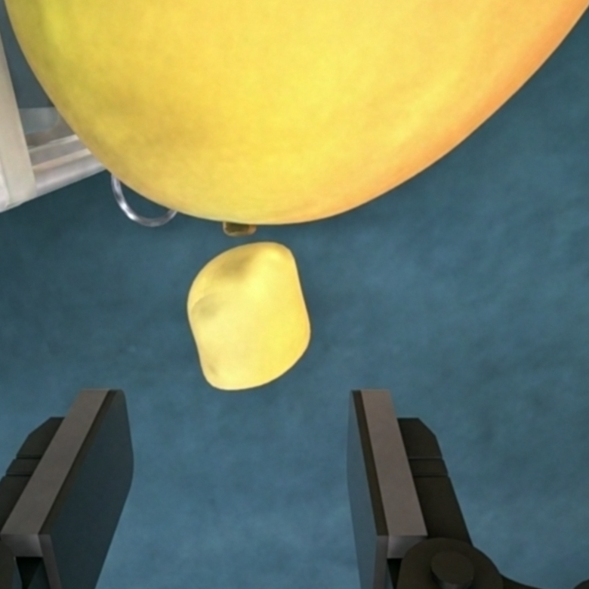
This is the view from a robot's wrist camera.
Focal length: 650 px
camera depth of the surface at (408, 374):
8.1 inches
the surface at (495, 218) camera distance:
7.3 inches
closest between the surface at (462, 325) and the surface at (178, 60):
the surface at (178, 60)
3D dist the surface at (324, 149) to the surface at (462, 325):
4.5 inches
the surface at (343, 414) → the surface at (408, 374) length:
1.0 inches
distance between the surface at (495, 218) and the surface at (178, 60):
4.8 inches
